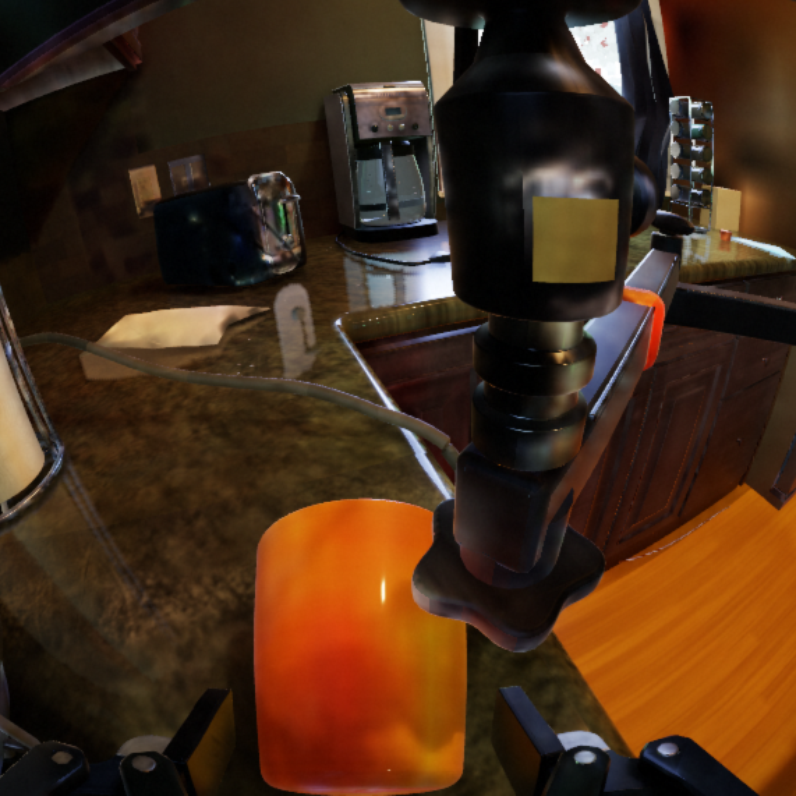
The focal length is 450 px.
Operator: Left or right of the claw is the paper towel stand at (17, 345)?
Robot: The lateral correction needed for the paper towel stand at (17, 345) is to the left.
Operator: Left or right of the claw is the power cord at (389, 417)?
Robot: The lateral correction needed for the power cord at (389, 417) is to the right.
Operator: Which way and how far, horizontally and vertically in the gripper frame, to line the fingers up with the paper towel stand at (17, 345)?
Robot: To line the gripper up with the paper towel stand at (17, 345) in its own frame, it should move 25.6 centimetres to the left and 15.3 centimetres up.
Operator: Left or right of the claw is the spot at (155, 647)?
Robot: The lateral correction needed for the spot at (155, 647) is to the left.
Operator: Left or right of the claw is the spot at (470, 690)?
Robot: The lateral correction needed for the spot at (470, 690) is to the right.
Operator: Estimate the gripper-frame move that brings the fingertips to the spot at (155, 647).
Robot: In the gripper's frame, the offset from the fingertips to the spot at (155, 647) is 9.3 centimetres to the left, 1.1 centimetres down and 5.3 centimetres forward.
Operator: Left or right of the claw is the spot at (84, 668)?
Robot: The lateral correction needed for the spot at (84, 668) is to the left.
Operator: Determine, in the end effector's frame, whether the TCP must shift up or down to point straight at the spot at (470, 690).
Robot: For pointing at the spot at (470, 690), the required vertical shift in the gripper's frame is down.
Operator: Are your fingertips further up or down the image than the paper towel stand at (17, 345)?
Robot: The fingertips are further down in the image.
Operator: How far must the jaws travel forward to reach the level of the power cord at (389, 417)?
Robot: The remaining forward travel before the fingers are even with the power cord at (389, 417) is 15.9 centimetres.
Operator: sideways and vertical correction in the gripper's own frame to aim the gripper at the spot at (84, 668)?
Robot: In the gripper frame, pointing the fingers straight at the spot at (84, 668) calls for a shift of 12.8 centimetres to the left and 2.4 centimetres down.
